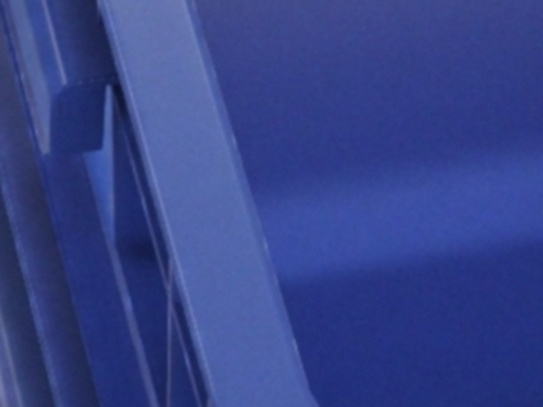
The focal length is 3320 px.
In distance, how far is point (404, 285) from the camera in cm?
72.0

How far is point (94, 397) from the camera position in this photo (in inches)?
27.76

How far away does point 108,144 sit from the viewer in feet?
2.24

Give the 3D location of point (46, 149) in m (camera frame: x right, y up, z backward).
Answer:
(-0.040, 0.010, -0.586)

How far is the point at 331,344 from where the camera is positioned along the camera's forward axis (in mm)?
710

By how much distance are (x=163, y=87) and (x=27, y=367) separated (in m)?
0.20

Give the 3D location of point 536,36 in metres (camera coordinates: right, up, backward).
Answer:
(0.061, 0.038, -0.761)

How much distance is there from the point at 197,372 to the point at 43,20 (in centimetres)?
7.3

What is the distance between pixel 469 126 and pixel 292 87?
1.60 inches

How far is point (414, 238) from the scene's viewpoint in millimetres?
727

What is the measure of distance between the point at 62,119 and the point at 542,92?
200 mm

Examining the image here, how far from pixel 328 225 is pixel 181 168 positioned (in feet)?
0.64

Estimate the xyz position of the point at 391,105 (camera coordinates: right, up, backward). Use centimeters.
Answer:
(2.7, 2.2, -74.7)

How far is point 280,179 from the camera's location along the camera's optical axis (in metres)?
0.73

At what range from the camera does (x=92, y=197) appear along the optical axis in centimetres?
72.5

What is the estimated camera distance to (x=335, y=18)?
76.0 cm

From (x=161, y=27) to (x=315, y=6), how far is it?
214 mm

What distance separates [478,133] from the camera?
0.74m
